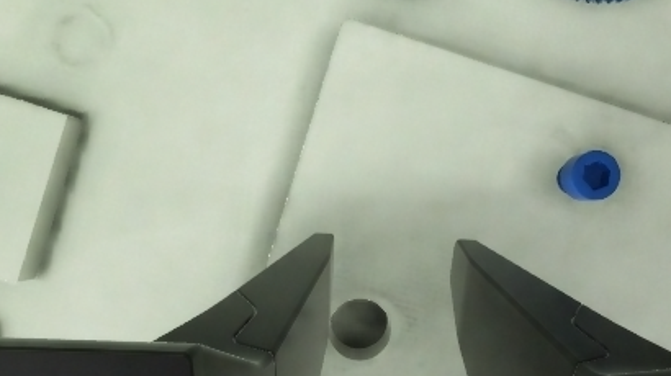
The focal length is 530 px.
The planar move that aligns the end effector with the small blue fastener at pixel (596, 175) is 5.5cm to the right and 0.7cm up.
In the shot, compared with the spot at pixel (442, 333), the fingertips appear higher.
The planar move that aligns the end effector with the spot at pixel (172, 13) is 6.2cm to the left and 4.3cm up.
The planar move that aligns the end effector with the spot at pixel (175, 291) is 6.2cm to the left and 3.1cm down.
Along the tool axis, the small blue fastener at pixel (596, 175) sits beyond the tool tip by 3.2cm.
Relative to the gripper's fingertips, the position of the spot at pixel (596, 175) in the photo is higher.
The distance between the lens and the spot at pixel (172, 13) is 15.7cm.
